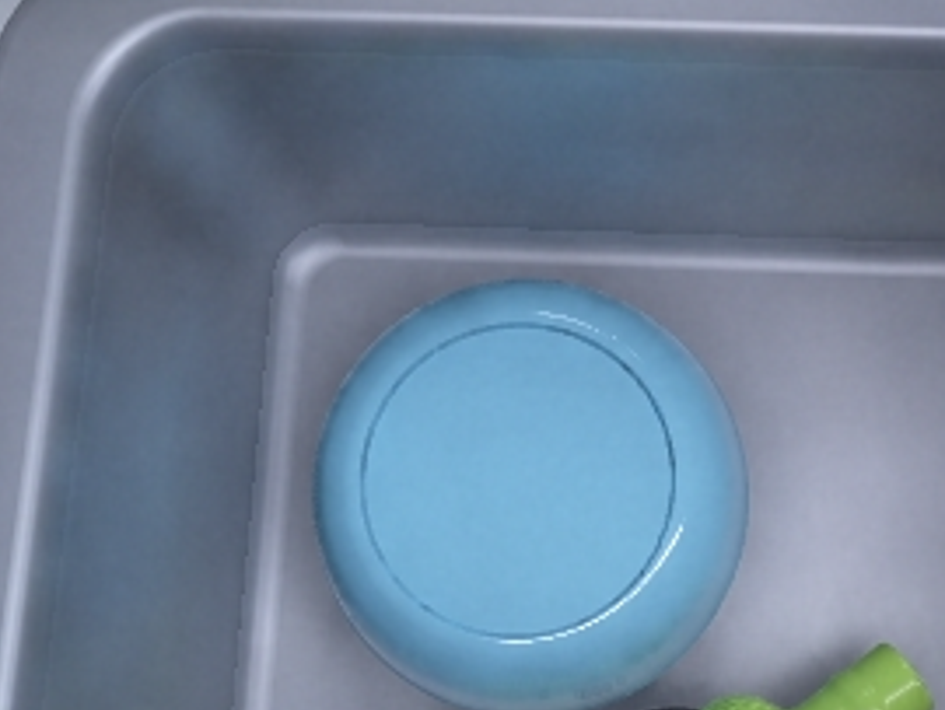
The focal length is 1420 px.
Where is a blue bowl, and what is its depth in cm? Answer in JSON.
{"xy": [540, 414], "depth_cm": 22.3}
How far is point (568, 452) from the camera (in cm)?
22.2
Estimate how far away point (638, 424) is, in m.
0.222
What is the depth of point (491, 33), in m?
0.193
